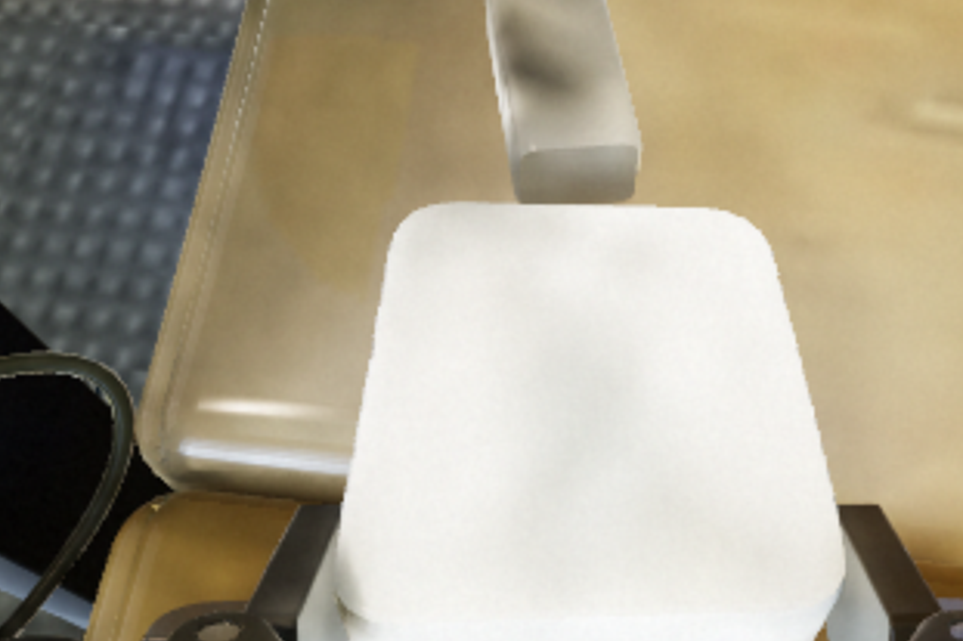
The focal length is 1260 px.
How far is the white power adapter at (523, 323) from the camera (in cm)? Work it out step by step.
Physical size ≈ 6.6 cm
Edge pixels: (374, 329), (789, 315)
Apparent size = √((789 − 374)² + (329 − 315)²) = 415 px
Depth = focal length × physical size ÷ apparent size = 1260 × 6.6 ÷ 415 = 20.0 cm
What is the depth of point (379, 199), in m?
0.432
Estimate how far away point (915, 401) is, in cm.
40.9
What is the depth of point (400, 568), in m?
0.174
